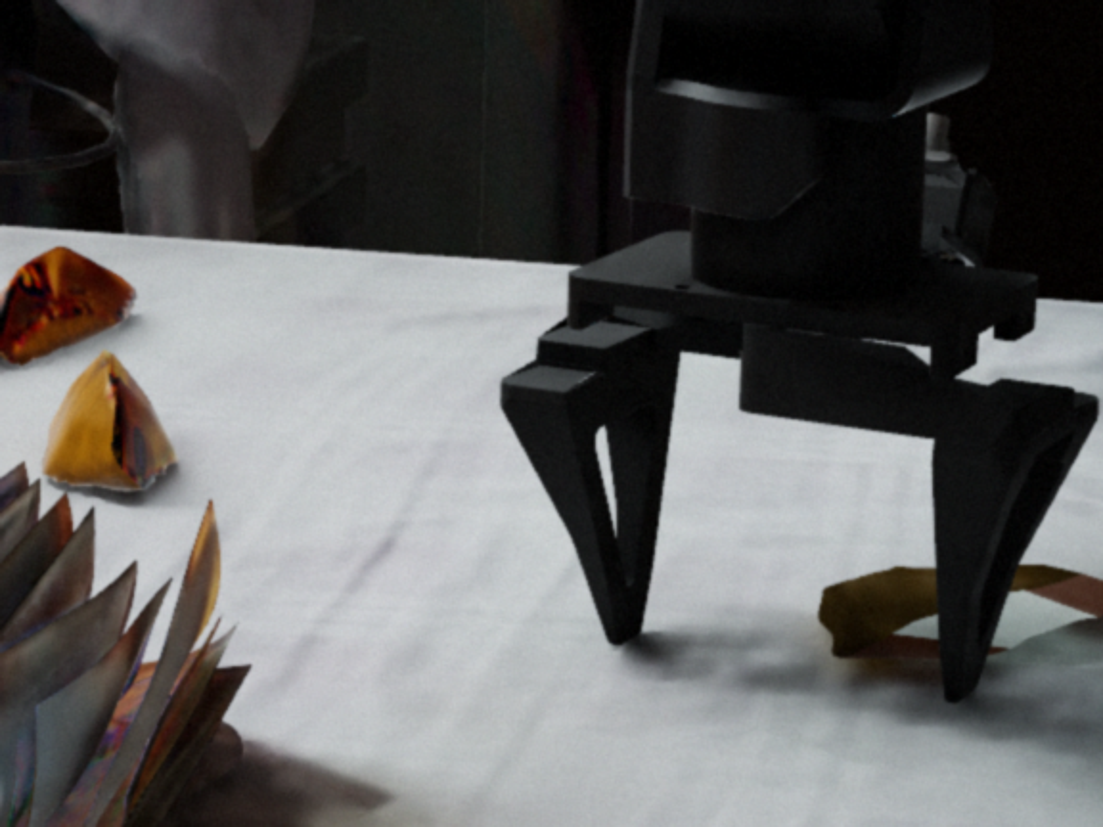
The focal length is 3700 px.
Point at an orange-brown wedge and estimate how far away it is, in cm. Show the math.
Position in the image: (39, 301)
Edges: (38, 256), (76, 342)
Size in the image = sqrt((76 - 38)^2 + (342 - 256)^2) = 94 px
Real size: about 3.2 cm
Distance = focal length * real size / size in the image = 3700 * 3.2 / 94 = 126.0 cm
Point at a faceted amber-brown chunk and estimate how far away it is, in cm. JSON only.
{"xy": [131, 439], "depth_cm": 106.3}
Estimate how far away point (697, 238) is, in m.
0.90
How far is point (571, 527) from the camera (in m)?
0.93
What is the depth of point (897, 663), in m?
0.94
